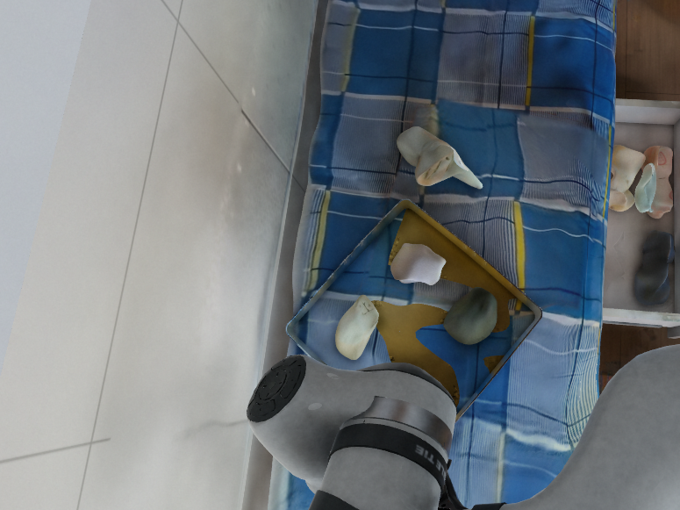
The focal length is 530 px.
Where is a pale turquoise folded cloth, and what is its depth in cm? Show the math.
Pixel: (643, 197)
Edge pixels: (642, 212), (649, 163)
Apparent size = √((649 − 642)² + (212 − 163)²) = 49 px
Actual size ≈ 10.0 cm
Distance from the camera = focal length × actual size ÷ apparent size = 530 × 10.0 ÷ 49 = 108.2 cm
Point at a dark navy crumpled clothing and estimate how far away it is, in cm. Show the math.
Pixel: (654, 268)
Edge pixels: (649, 305), (659, 231)
Apparent size = √((659 − 649)² + (305 − 231)²) = 75 px
Actual size ≈ 15.0 cm
Distance from the camera = focal length × actual size ÷ apparent size = 530 × 15.0 ÷ 75 = 106.0 cm
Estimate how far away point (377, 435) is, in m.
0.41
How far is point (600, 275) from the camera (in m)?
0.86
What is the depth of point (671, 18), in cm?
135.1
